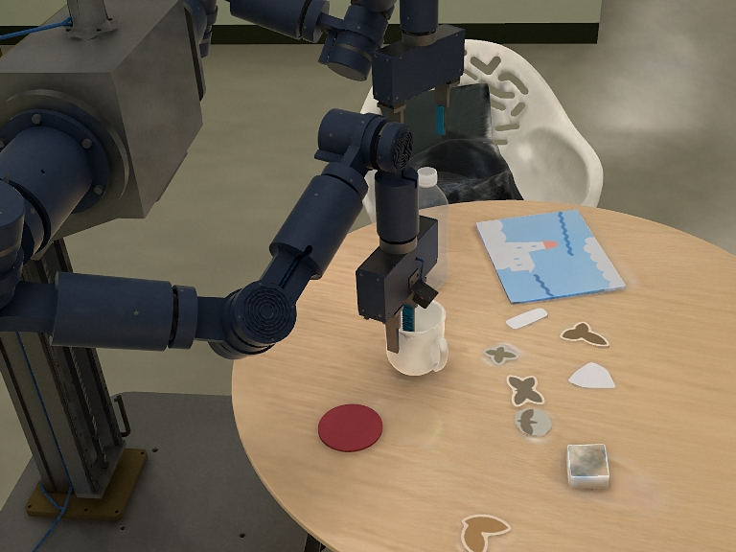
The real width of the small grey box is roughly 0.05 meters.
The vector from the small grey box located at column 590, row 473 to the white sticker located at column 591, row 379 has a length of 0.21 meters.
To fit around the red coaster, the fingers should spread 0.09 meters.
Looking at the small grey box and the white sticker located at column 591, row 379, the one further back is the white sticker.
The real-world distance between the brown sticker located at column 494, row 526 and the light blue thin booklet located at column 538, row 247 is approximately 0.65 meters.
